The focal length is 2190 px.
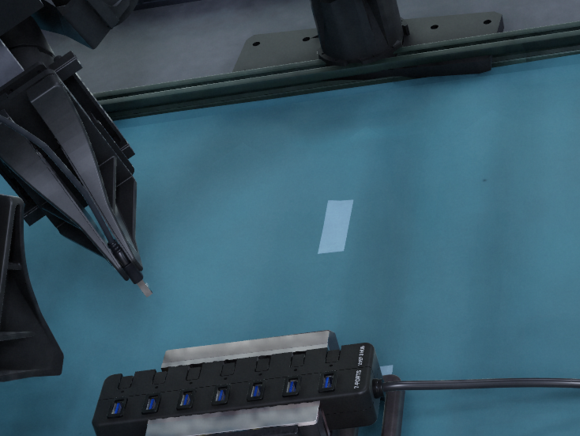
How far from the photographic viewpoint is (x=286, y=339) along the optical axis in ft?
4.190

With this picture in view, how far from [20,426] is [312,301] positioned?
0.657 feet

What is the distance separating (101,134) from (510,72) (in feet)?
1.195

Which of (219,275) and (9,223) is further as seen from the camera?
(219,275)

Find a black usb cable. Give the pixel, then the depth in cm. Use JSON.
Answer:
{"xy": [102, 223], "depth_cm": 129.2}

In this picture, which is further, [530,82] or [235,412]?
[530,82]

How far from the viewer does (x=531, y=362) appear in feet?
4.254

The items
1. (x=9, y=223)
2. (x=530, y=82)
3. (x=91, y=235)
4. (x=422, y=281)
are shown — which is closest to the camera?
(x=9, y=223)

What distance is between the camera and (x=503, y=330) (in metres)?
1.327

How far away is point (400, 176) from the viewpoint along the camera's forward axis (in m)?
1.492

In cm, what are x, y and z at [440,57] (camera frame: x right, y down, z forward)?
(10.8, -11.5, 157.7)

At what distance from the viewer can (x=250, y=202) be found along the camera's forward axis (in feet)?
4.953

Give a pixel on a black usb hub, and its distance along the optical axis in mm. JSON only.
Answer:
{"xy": [355, 387], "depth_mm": 1222}

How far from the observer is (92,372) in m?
1.392

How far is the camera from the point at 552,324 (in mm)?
1321

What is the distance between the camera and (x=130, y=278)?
130.5 centimetres

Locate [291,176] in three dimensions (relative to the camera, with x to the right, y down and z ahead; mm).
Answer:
(1, -29, 1525)

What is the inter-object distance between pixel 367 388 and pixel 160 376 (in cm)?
13.2

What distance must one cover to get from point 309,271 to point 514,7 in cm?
33.2
